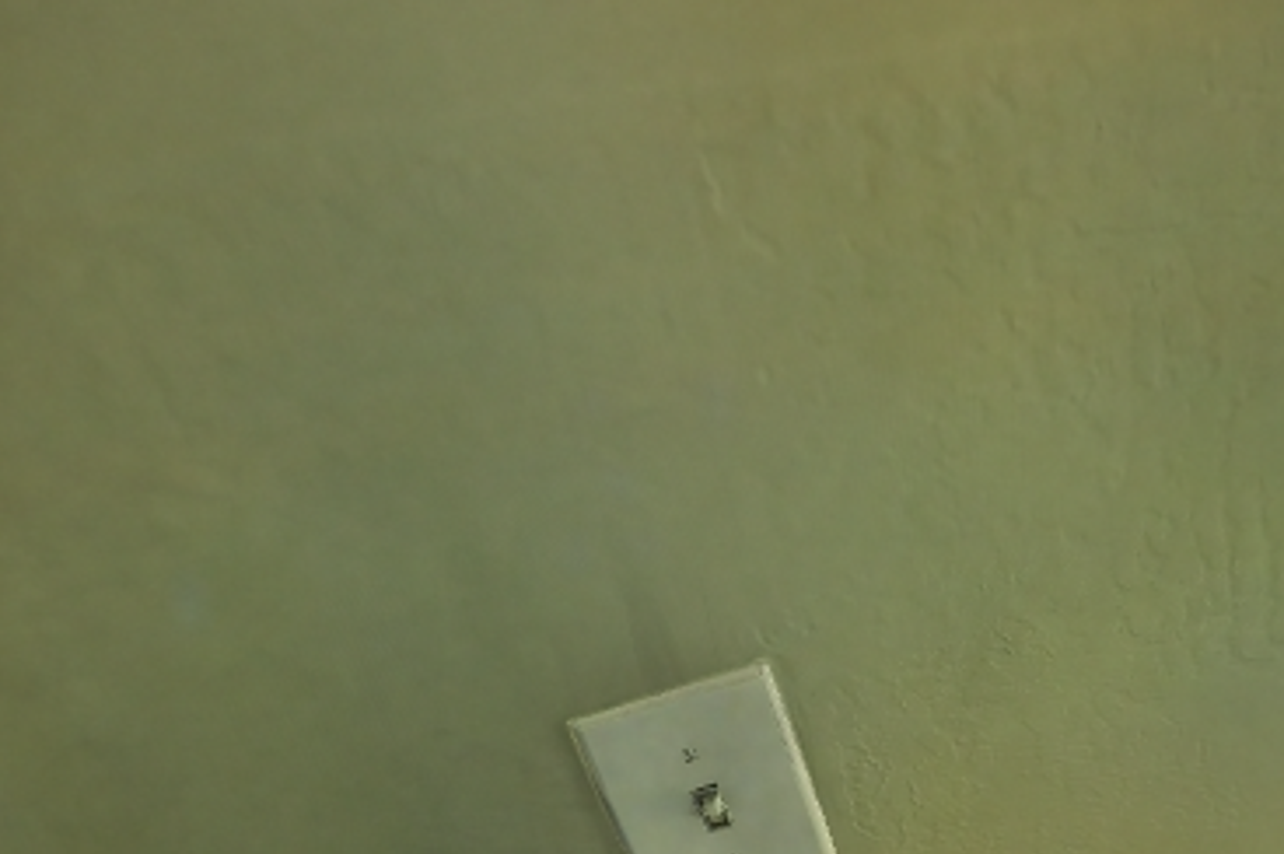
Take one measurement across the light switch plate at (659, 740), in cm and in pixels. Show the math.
Actual span ≈ 8.1 cm
Edges: (616, 834), (807, 770)
Apparent span = √((807 - 616)² + (834 - 770)²) = 201 px
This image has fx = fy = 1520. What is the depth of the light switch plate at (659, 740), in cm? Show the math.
Depth = focal length · actual span / apparent span = 1520 · 8.1 / 201 = 61.3 cm
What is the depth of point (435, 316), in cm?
49.2
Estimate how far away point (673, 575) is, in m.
0.554
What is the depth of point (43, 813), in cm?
58.9
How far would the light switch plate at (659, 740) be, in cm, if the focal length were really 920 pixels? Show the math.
Depth = focal length · actual span / apparent span = 920 · 8.1 / 201 = 37.1 cm
